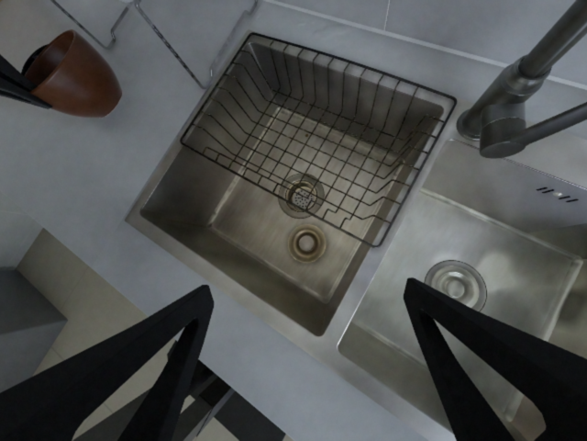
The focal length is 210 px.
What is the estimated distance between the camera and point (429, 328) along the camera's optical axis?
8.4cm

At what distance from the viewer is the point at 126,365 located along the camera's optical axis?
62 mm

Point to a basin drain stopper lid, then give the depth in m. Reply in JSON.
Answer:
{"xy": [311, 239], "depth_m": 0.461}

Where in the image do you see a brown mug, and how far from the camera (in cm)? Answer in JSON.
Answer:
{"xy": [68, 61], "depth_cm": 27.3}

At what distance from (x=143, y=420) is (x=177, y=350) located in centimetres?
2.1

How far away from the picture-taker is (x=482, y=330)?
2.16 inches

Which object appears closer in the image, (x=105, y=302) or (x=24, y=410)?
(x=24, y=410)

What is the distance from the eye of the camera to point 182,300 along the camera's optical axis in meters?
0.089

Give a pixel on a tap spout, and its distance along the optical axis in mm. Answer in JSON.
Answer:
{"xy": [545, 52], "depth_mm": 162}

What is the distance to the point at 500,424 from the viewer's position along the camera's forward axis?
0.205 ft

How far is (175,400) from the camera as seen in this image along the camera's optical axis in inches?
3.21

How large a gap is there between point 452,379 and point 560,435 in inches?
1.49

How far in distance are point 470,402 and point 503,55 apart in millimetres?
437

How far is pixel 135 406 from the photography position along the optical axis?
475mm

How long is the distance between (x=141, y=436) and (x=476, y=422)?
0.370ft

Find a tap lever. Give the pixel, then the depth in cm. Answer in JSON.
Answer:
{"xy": [515, 131], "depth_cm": 19.8}

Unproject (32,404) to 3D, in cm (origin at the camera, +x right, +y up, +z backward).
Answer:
(-5.1, -3.7, -4.6)

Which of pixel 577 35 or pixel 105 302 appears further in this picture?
pixel 105 302

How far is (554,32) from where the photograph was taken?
5.95 inches

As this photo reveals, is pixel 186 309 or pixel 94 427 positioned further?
pixel 94 427

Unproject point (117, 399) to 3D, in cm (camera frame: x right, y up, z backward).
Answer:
(-97.5, -102.3, -128.6)
